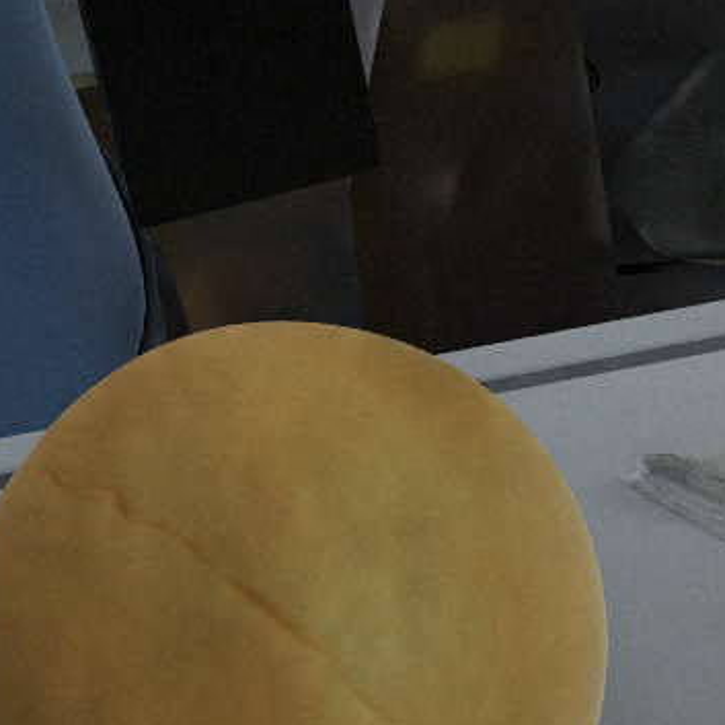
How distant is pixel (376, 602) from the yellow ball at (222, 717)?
0.02 m.
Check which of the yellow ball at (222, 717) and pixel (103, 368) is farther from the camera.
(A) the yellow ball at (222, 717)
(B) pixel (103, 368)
(B)
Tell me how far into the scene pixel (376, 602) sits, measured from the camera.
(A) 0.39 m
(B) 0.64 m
(A)
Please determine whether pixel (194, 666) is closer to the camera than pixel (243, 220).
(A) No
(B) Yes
(B)
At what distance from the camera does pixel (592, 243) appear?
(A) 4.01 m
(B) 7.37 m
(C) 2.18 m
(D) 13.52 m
(C)
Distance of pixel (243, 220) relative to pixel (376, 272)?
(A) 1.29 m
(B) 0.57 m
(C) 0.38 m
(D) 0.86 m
(C)
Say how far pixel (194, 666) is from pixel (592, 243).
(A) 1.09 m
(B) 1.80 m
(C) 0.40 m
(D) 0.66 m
(B)
